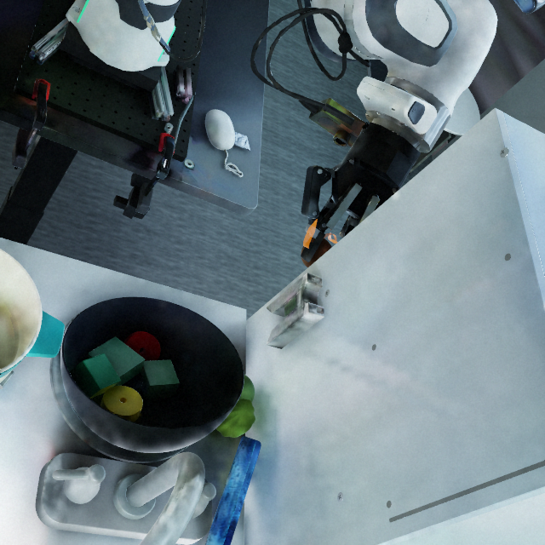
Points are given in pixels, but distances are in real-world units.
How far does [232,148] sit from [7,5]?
46.0cm

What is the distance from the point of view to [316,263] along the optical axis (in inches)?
28.73

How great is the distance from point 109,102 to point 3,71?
0.174 meters

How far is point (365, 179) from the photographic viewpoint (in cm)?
85.1

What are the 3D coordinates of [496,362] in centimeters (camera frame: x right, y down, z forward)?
(14.7, 5.9, 48.7)

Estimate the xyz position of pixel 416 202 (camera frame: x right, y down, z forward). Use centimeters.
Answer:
(11.9, -5.8, 61.4)

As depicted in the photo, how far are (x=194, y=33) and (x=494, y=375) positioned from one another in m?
1.177

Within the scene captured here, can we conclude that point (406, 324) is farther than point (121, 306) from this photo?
No

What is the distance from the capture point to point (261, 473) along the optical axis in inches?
27.86

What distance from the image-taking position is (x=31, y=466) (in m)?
0.626

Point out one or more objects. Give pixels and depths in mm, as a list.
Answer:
- green block (157, 370): 731 mm
- blue slab (249, 450): 674 mm
- white mouse (216, 121): 1372 mm

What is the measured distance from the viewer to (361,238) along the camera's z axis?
2.203 ft

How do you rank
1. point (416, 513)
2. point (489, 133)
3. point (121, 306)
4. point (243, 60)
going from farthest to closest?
point (243, 60)
point (121, 306)
point (489, 133)
point (416, 513)

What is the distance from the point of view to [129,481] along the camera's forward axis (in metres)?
0.640

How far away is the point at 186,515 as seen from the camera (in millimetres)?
504

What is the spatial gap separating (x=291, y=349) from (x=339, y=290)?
8.5cm

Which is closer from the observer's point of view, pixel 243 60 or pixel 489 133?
pixel 489 133

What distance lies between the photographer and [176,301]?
0.789 metres
